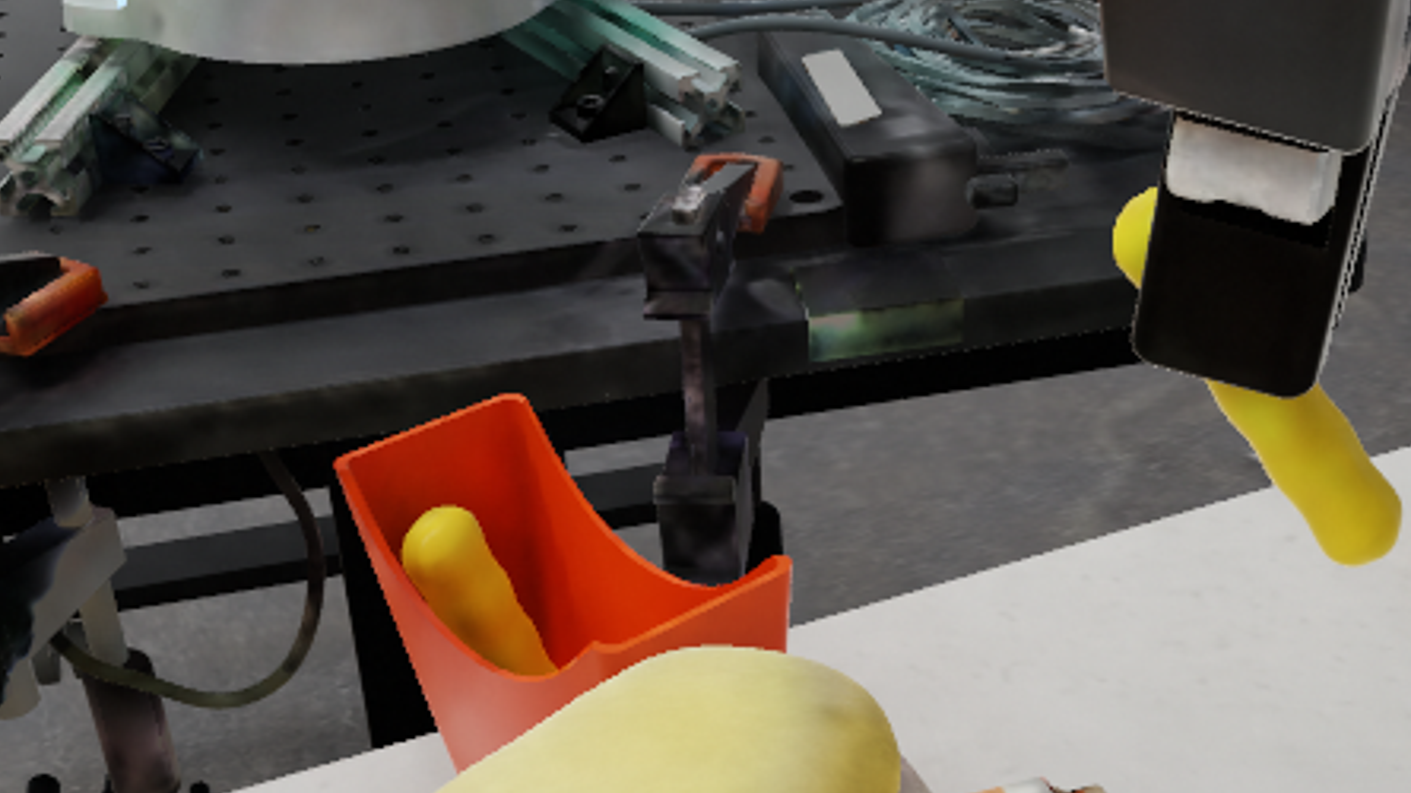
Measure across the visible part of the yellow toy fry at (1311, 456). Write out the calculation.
True span ≈ 1.2 cm
Edge pixels: (1275, 483), (1352, 428)
Span in the image = √((1352 − 1275)² + (483 − 428)²) = 95 px
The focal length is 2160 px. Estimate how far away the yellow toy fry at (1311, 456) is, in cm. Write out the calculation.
Depth = focal length × true span / span in the image = 2160 × 1.2 / 95 = 27.3 cm
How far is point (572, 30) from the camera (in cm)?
76.9
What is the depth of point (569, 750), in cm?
16.4
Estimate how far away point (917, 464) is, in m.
2.218
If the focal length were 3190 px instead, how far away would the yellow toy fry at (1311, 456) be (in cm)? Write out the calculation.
Depth = focal length × true span / span in the image = 3190 × 1.2 / 95 = 40.3 cm
